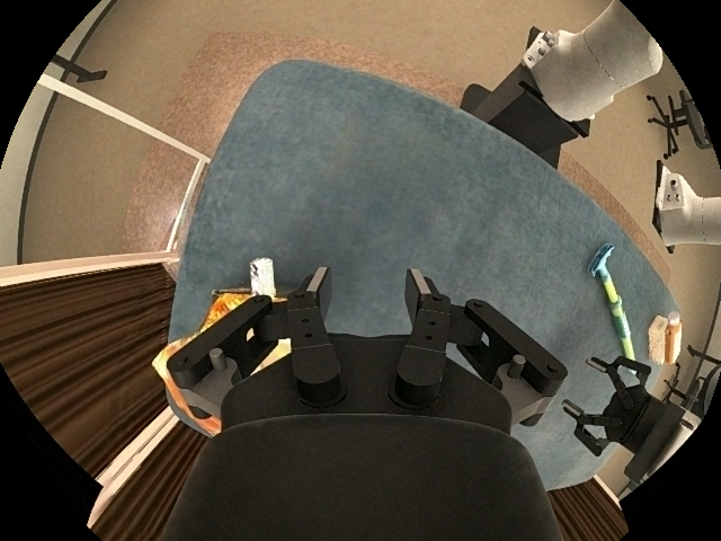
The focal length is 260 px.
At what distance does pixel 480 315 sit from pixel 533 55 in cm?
52.3

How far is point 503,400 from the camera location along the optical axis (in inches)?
2.27

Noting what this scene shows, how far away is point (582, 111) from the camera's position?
0.264m

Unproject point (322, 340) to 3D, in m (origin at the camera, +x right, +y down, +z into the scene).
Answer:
(-0.012, 0.022, 0.076)

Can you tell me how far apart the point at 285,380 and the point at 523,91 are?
1.703 feet

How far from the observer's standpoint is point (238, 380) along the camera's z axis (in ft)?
0.256

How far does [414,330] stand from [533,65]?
1.666ft

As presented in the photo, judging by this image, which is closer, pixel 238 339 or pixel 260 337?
pixel 238 339

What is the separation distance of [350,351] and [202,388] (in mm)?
52

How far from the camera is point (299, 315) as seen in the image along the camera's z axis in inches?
3.56

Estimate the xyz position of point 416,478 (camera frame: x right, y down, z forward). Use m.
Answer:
(0.006, 0.022, 0.020)

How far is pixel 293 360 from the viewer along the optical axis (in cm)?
6.4

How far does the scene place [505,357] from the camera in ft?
0.268

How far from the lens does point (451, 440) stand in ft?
0.084

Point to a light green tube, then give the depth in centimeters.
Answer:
[598, 262], 32.4 centimeters

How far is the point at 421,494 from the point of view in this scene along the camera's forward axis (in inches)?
0.73

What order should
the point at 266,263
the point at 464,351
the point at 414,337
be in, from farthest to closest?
the point at 266,263
the point at 464,351
the point at 414,337

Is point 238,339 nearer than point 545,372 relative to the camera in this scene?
No
